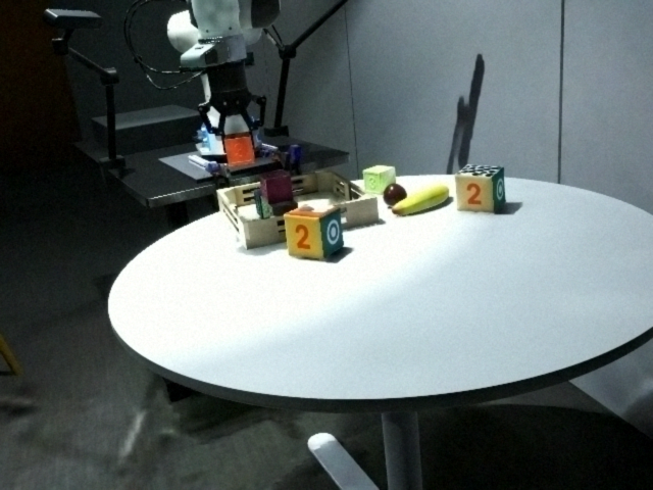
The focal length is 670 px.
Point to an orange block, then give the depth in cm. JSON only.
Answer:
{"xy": [234, 142], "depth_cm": 132.7}

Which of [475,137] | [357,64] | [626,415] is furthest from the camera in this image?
[357,64]

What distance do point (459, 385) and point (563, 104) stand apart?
126.9 cm

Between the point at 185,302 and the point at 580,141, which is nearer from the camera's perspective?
the point at 185,302

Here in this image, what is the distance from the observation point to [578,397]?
196.3cm

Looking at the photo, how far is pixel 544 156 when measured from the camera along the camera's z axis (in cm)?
194.1

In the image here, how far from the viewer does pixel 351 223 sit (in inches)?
53.20

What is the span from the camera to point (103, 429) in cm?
206.9

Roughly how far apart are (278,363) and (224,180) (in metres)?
0.95

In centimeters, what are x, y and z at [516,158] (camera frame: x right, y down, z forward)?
(58.5, -26.5, 207.0)

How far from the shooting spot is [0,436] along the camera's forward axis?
2.09m

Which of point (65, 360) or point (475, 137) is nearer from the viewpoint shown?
point (475, 137)

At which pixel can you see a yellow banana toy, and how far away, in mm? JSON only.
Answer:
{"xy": [438, 197], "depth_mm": 1419}

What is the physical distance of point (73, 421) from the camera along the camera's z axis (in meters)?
2.13

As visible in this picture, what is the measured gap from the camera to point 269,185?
53.23 inches

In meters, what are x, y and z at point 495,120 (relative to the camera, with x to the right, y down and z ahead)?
(0.537, -0.394, 2.138)

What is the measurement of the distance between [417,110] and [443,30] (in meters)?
0.37

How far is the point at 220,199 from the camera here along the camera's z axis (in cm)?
151.0

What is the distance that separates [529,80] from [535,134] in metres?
0.16
